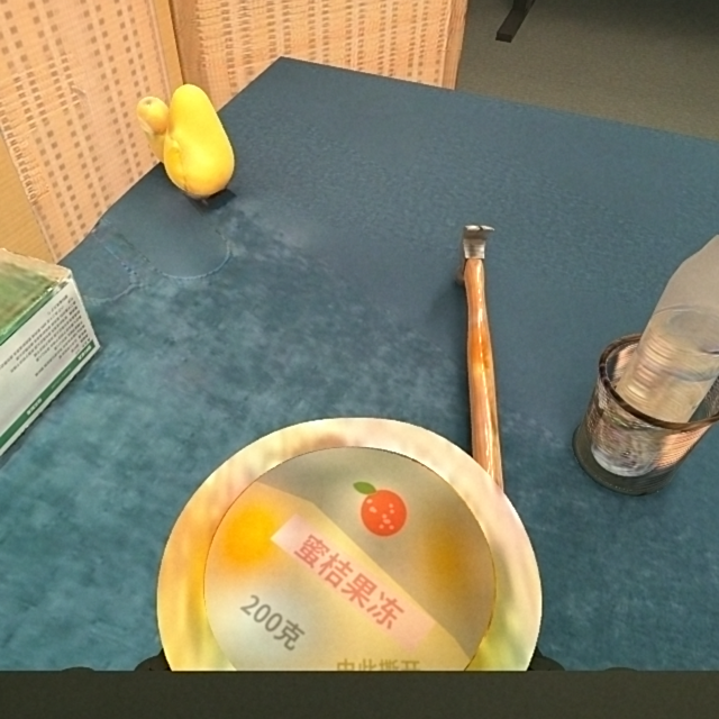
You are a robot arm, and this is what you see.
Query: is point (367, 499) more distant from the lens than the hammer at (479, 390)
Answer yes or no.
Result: No
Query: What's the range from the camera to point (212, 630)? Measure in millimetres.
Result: About 148 millimetres
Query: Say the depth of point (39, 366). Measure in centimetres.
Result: About 53.4 centimetres
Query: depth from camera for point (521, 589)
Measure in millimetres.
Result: About 155 millimetres
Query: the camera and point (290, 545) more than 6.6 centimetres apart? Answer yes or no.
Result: Yes
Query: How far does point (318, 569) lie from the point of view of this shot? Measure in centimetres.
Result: About 15.8 centimetres
